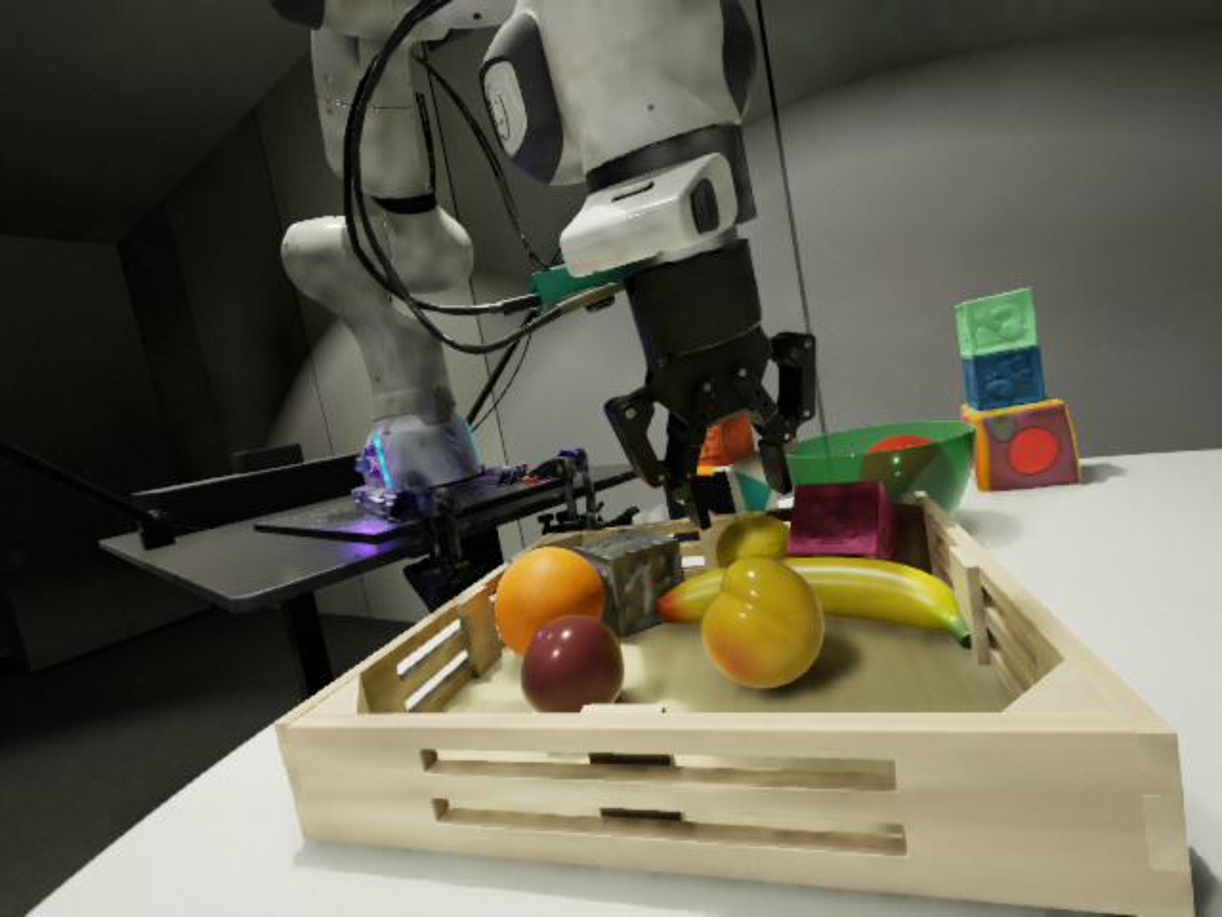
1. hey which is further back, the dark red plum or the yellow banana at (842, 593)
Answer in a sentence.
That would be the yellow banana.
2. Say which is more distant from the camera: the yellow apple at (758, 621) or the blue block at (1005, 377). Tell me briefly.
Looks like the blue block.
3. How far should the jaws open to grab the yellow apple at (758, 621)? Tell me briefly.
54 millimetres or so.
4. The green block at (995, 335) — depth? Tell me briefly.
About 539 millimetres from the camera.
